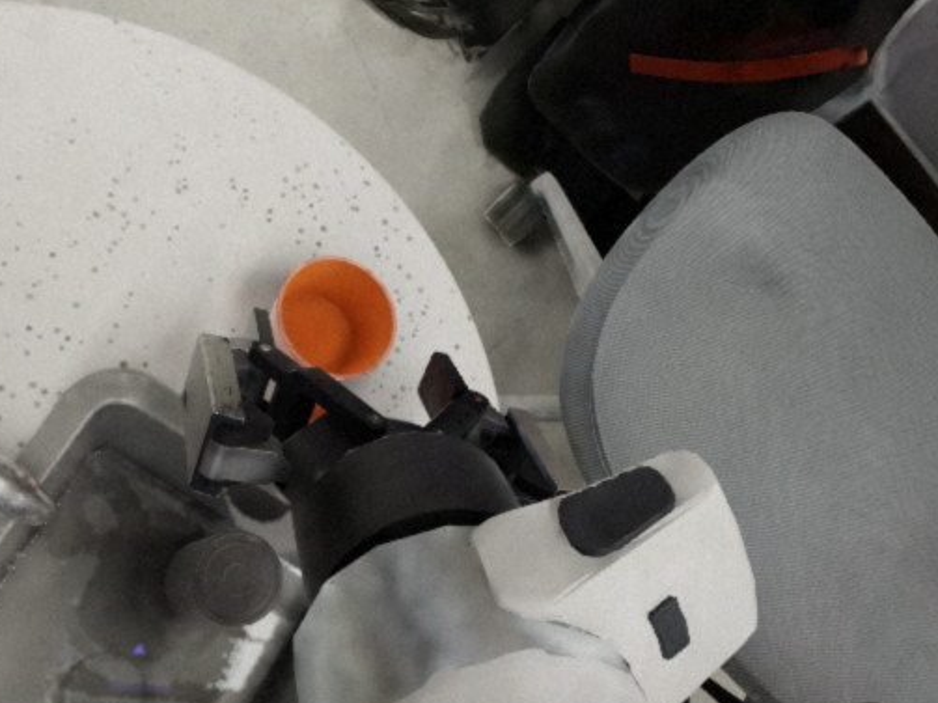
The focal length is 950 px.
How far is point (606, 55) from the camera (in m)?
1.054
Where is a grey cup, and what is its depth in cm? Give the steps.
Position in the image: (198, 586)
Edges: (223, 533), (223, 626)
Size in pixels = 626 - 533 = 93 px
Physical size: about 4.1 cm
Distance from the camera = focal length * physical size / size in pixels = 950 * 4.1 / 93 = 41.9 cm
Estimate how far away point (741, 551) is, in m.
0.253
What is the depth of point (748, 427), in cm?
73.2
